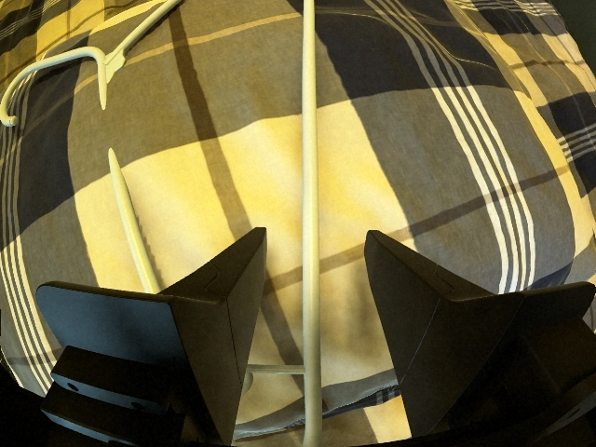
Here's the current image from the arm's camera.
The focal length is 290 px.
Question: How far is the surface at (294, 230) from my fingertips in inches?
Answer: 0.9 inches.

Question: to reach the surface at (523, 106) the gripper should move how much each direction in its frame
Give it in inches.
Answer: Right by 7.1 inches, up by 2.4 inches, forward by 4.0 inches.

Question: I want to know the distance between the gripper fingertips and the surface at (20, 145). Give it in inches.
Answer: 8.5 inches.

